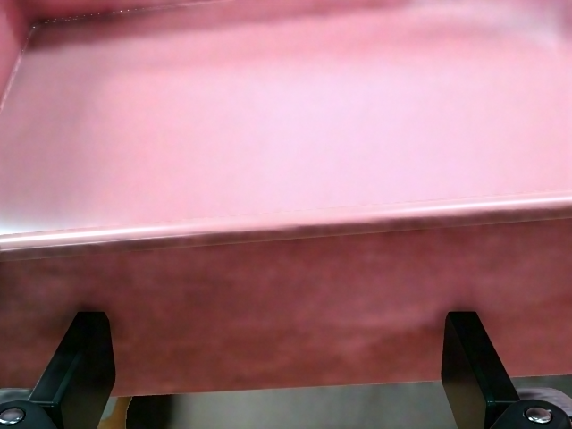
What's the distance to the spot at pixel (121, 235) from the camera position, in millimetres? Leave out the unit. 131
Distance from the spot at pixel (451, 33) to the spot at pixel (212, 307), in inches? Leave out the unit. 7.9
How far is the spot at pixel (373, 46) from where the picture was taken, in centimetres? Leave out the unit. 30.7
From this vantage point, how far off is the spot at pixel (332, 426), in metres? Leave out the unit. 0.351
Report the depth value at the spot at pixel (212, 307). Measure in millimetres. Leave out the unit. 161
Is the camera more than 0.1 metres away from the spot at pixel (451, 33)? Yes.
